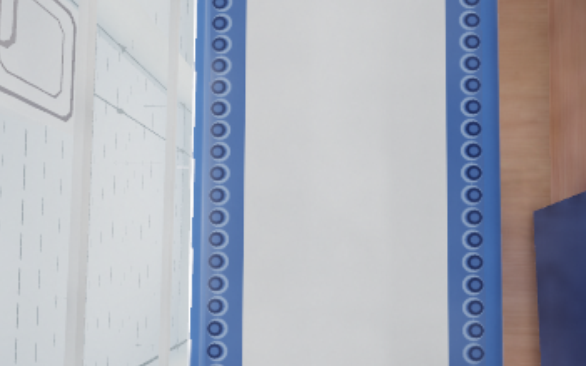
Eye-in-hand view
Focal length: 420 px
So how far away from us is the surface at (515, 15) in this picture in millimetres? roughly 724 mm
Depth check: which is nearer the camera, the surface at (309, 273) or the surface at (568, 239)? the surface at (309, 273)
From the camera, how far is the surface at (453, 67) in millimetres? roughly 50 mm
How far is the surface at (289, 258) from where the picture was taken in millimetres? roughly 48 mm
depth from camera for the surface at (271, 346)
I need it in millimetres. roughly 47 mm
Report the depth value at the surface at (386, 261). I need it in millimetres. roughly 47 mm
